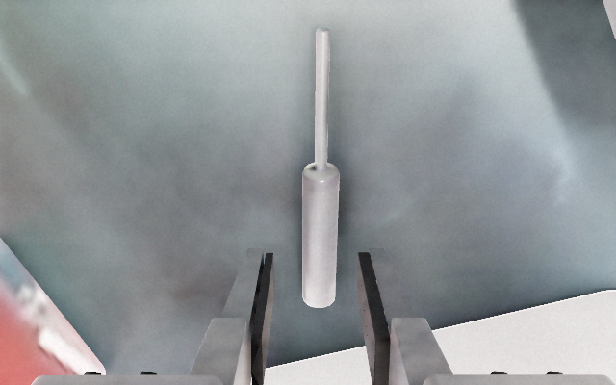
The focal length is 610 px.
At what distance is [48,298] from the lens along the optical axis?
206 millimetres

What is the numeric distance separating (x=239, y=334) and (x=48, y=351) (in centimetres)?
11.2

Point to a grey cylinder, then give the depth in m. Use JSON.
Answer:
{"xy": [318, 232], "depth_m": 0.180}

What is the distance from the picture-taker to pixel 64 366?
0.201m

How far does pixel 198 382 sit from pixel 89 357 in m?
0.150

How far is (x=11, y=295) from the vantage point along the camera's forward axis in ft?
0.619

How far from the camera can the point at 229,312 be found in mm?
130

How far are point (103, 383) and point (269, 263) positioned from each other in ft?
0.245

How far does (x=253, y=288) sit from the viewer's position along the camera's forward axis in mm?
141

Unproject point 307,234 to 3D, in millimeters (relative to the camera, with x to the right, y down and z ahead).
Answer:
(0, 12, 182)

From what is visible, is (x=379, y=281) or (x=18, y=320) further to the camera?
(x=18, y=320)

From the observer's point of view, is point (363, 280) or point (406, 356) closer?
point (406, 356)

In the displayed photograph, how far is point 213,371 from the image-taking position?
0.101 meters

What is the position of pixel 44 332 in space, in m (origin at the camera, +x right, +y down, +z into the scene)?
(-0.085, 0.045, 0.198)

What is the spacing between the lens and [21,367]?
0.597 feet

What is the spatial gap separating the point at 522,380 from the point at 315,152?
0.321ft

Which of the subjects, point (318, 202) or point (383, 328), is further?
point (318, 202)

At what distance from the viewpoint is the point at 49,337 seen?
0.199m
